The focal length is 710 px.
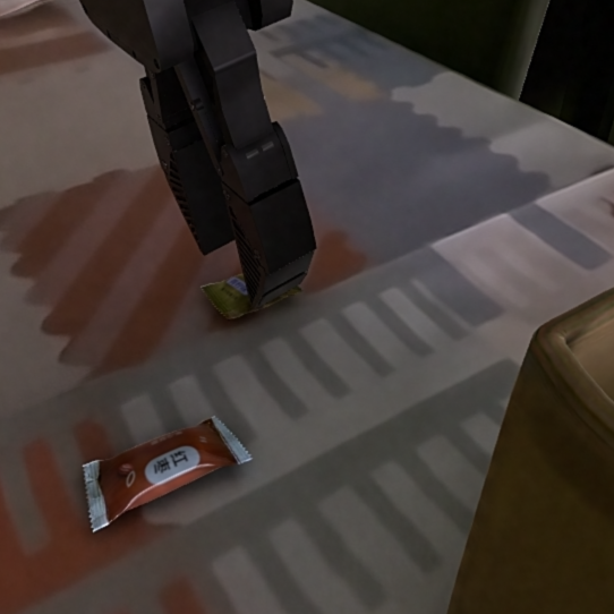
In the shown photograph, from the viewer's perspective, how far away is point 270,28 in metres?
0.705

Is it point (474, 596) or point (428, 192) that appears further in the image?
point (428, 192)

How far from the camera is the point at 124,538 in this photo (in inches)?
10.79

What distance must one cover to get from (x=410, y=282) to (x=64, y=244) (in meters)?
0.206

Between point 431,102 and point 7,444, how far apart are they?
0.416m

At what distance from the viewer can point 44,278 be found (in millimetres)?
400

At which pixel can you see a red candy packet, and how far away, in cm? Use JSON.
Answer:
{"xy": [146, 483], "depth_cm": 27.8}

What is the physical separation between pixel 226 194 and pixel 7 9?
0.541 m

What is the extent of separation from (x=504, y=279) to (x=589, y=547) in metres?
0.275

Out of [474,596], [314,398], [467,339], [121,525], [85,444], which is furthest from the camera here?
[467,339]

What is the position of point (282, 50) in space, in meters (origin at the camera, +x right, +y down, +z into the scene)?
(-0.023, -0.237, 0.661)

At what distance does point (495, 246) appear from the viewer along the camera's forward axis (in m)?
0.421

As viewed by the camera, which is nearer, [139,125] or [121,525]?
[121,525]

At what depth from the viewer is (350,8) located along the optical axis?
0.835m

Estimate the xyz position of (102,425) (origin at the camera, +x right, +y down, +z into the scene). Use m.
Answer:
(-0.091, 0.053, 0.317)

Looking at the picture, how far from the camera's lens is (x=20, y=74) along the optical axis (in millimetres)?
622

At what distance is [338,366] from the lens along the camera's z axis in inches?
13.60

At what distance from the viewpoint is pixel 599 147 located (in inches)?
20.24
